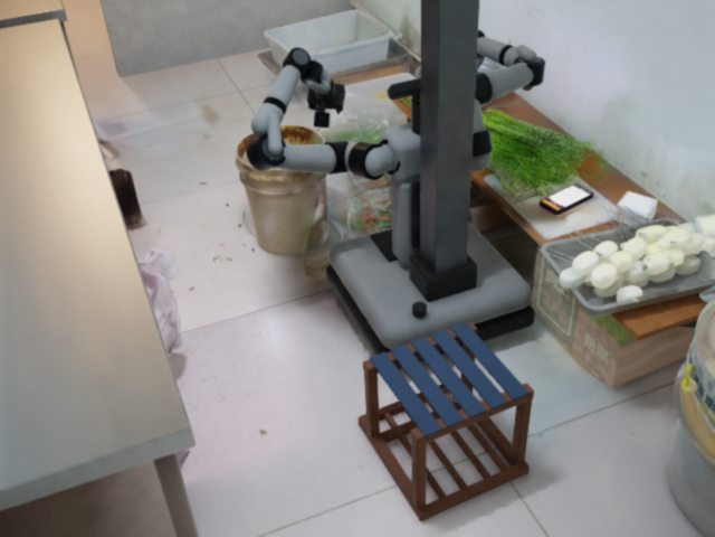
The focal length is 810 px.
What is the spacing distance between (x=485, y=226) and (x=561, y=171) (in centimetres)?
42.0

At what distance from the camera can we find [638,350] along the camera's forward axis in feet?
7.22

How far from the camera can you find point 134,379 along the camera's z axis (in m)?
1.23

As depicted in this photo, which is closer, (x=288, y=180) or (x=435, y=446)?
(x=435, y=446)

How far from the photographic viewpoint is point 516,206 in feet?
7.94

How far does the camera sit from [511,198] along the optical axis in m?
2.45

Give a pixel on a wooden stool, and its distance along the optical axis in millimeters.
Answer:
(446, 418), 1816 millimeters

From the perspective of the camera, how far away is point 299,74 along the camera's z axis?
2.17 metres

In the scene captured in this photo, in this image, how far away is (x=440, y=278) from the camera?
2230 millimetres

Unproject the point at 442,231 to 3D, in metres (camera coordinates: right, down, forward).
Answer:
(0.228, -0.100, 2.156)

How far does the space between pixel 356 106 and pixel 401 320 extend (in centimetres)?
140.3

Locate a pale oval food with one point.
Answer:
(664,238)

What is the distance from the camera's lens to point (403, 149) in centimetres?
213.6

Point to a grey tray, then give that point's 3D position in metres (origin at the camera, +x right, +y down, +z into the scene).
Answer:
(704,278), at (0.907, 0.025, 2.114)

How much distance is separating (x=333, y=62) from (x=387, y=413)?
1.95m

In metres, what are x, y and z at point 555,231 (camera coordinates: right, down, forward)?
(0.567, -0.107, 2.310)

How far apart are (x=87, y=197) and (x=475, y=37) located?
93.1 centimetres

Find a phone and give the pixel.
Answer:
[574, 195]

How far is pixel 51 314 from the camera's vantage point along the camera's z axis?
136.3 cm

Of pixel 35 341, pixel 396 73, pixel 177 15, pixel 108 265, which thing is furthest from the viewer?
pixel 177 15

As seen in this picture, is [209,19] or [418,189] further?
[209,19]
